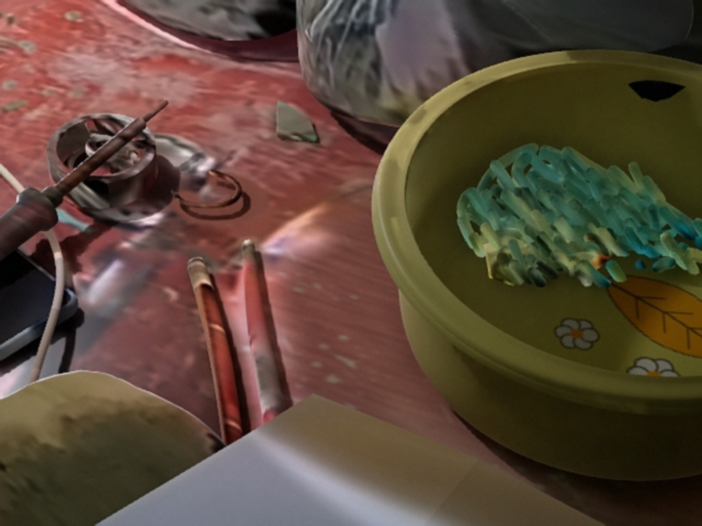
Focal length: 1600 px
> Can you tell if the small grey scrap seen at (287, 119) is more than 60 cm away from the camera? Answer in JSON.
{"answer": true}
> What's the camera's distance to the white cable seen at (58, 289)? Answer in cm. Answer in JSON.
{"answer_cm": 75.7}
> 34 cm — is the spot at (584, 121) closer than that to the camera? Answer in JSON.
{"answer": false}
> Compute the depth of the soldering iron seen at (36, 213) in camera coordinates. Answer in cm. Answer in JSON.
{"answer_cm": 77.5}
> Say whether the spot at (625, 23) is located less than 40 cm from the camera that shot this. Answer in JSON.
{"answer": false}
